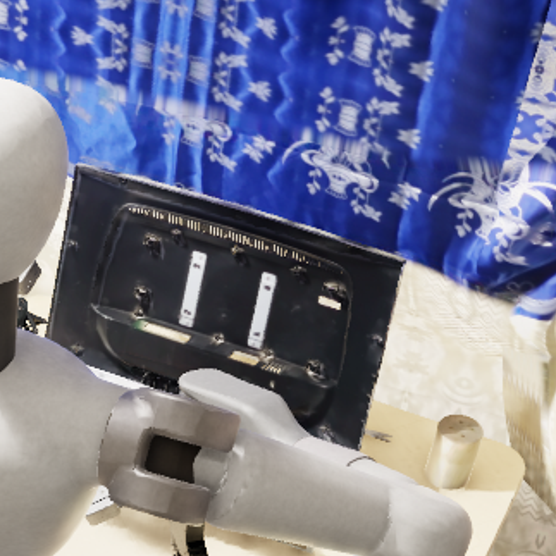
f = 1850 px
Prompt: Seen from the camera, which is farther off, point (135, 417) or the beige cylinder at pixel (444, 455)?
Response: The beige cylinder at pixel (444, 455).

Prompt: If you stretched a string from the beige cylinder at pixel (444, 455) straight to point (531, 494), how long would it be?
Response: 1.3 feet.

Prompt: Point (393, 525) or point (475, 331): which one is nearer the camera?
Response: Point (393, 525).

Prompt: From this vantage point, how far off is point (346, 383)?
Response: 8.3 feet.

